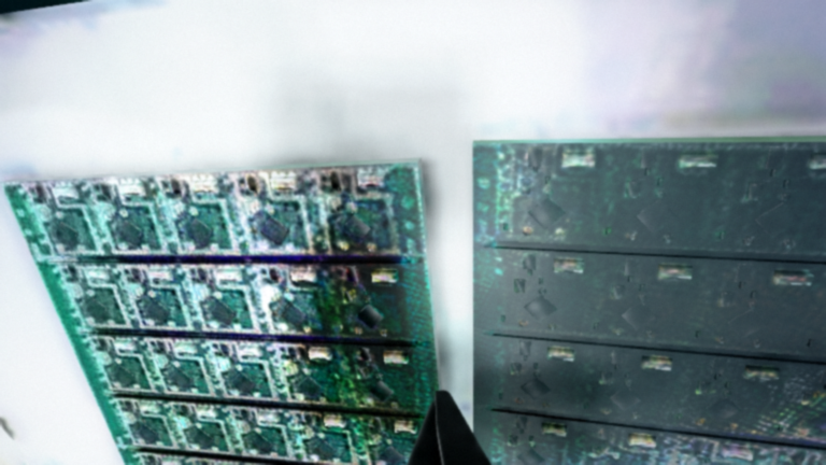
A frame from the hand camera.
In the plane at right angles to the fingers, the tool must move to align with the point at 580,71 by 0.025m right and 0.078m up.
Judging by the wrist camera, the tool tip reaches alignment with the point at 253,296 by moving up.
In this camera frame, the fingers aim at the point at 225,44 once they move up.
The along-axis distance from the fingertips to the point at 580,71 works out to 0.006m.
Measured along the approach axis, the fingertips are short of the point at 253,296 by 0.017m.
